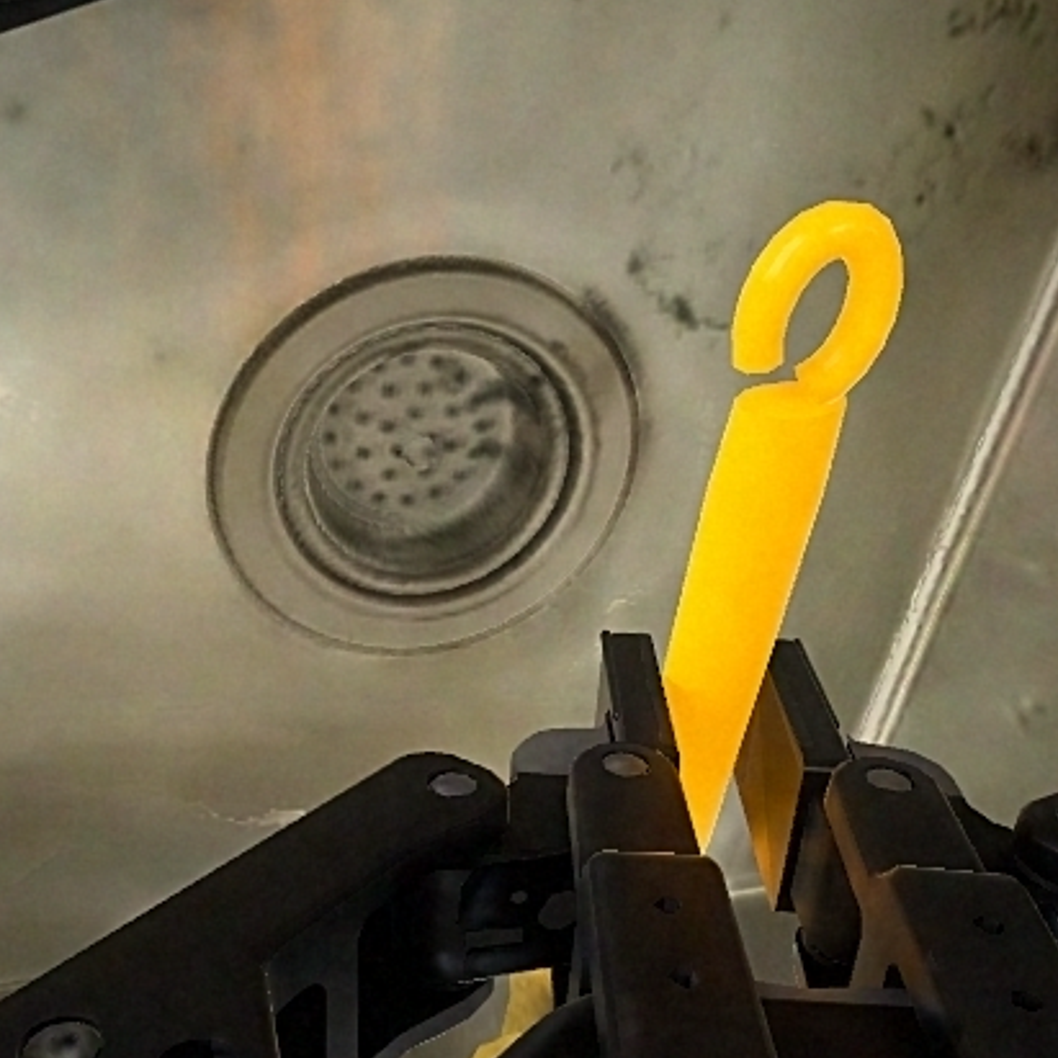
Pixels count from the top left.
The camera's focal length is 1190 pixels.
The sink drain strainer at [449, 487] width (m)? Format: JSON
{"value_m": 0.077}

Estimate how far from the lens the sink drain strainer at [449, 487] is. I need it in m. Format: JSON
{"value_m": 0.340}

What distance is the yellow sponge brush at [698, 675] from the camera at (m)? Format: JSON
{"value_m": 0.151}

